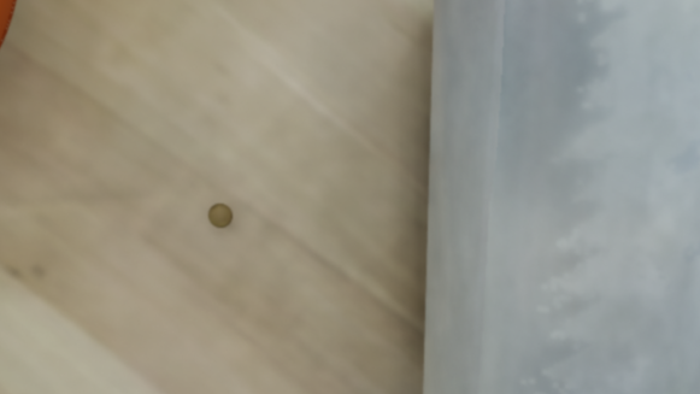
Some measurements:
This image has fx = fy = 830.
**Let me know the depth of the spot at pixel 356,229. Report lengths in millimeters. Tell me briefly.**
Close to 188 mm.

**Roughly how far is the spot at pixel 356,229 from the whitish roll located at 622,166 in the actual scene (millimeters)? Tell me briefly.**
Looks like 75 mm.

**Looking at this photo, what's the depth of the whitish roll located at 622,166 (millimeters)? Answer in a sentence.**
The whitish roll located at 622,166 sits about 127 mm away.

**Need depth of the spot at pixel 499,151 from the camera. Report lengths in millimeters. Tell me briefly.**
137 mm or so.

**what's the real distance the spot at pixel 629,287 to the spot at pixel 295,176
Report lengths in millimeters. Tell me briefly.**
About 84 mm, straight-line.

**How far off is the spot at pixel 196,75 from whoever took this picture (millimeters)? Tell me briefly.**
Roughly 188 mm from the viewpoint.

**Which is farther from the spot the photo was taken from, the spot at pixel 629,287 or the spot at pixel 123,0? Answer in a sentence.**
The spot at pixel 123,0 is the farther one.

